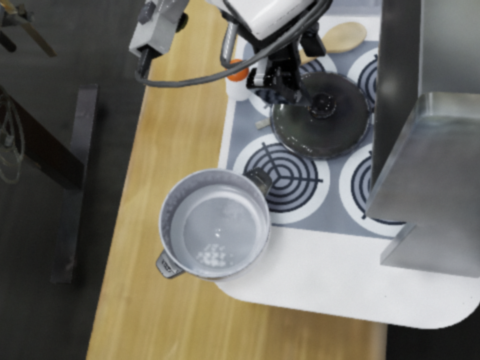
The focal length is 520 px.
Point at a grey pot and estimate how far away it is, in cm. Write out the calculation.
Pixel: (225, 241)
Edge pixels: (212, 281), (215, 168)
Span in pixels = √((215 − 212)² + (281 − 168)²) = 113 px
Real span ≈ 12.8 cm
Distance = focal length × real span ÷ span in pixels = 520 × 12.8 ÷ 113 = 58.9 cm
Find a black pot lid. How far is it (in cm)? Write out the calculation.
Pixel: (337, 135)
Edge pixels: (289, 151), (356, 83)
Span in pixels = √((356 − 289)² + (151 − 83)²) = 95 px
Real span ≈ 11.8 cm
Distance = focal length × real span ÷ span in pixels = 520 × 11.8 ÷ 95 = 64.6 cm
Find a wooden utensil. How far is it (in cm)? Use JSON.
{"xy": [347, 35], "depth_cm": 66.8}
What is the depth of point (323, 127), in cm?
61.9
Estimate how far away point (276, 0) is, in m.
0.361
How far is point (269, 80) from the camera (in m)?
0.461
